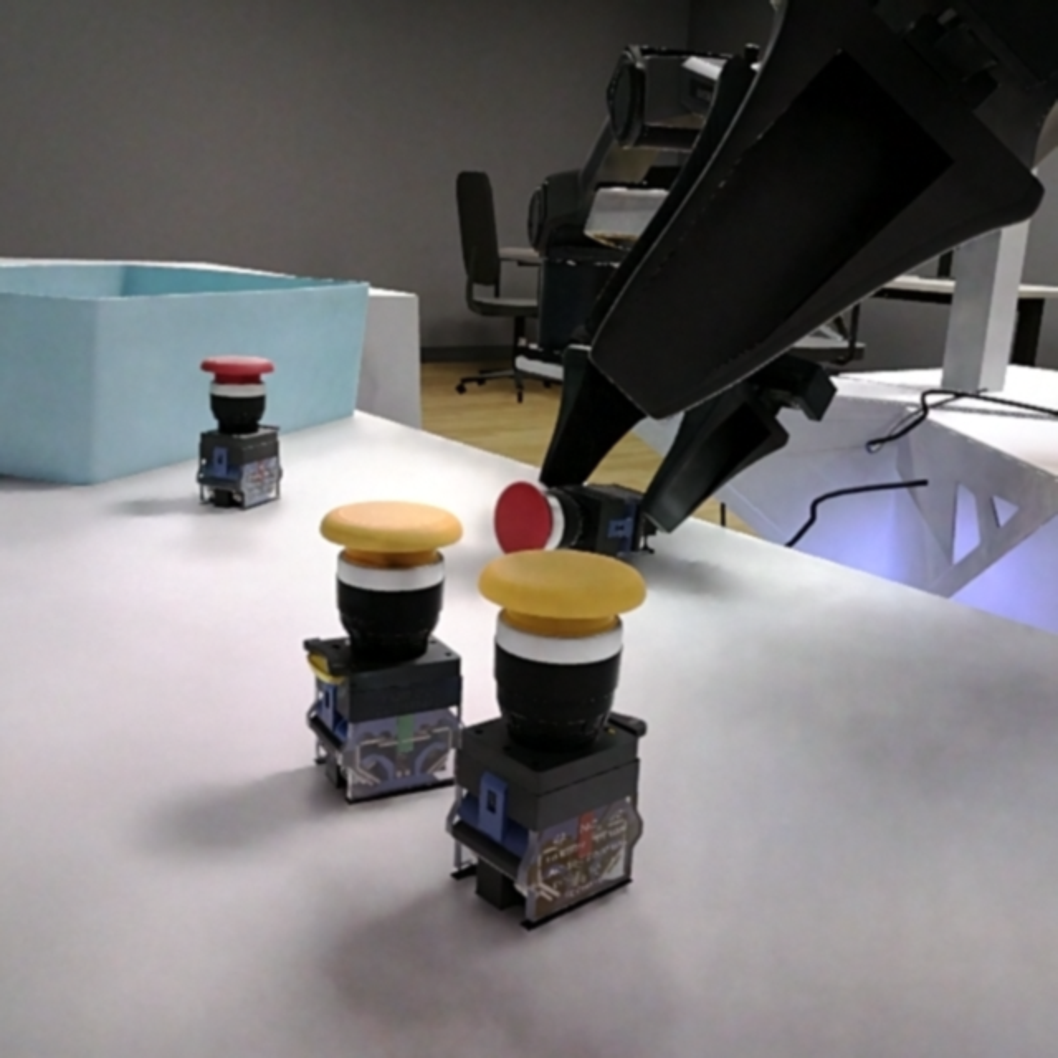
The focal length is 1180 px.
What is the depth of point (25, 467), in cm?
66.0
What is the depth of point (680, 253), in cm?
21.1
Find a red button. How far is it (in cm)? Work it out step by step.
Position in the image: (242, 476)
Endpoints: (239, 357), (239, 510)
Apparent size = 510 − 357 = 153 px
Actual size ≈ 8.1 cm
Distance from the camera = focal length × actual size ÷ apparent size = 1180 × 8.1 ÷ 153 = 62.5 cm
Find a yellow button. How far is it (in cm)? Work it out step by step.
Position in the image: (561, 633)
Endpoints: (530, 930), (581, 552)
Apparent size = √((581 − 530)² + (930 − 552)²) = 381 px
Actual size ≈ 8.5 cm
Distance from the camera = focal length × actual size ÷ apparent size = 1180 × 8.5 ÷ 381 = 26.3 cm
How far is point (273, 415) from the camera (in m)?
0.809
